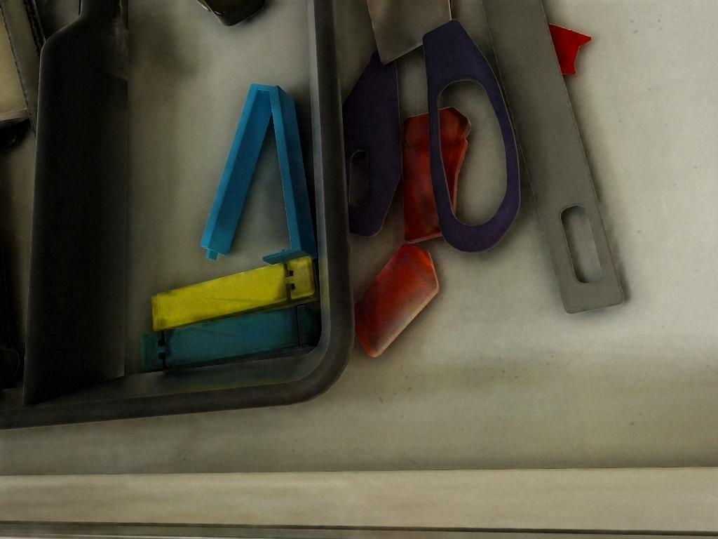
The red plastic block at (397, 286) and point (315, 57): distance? Approx. 79 millimeters.
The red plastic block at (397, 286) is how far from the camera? Approx. 241 millimeters.
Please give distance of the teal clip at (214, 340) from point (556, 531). Approx. 181 millimeters.
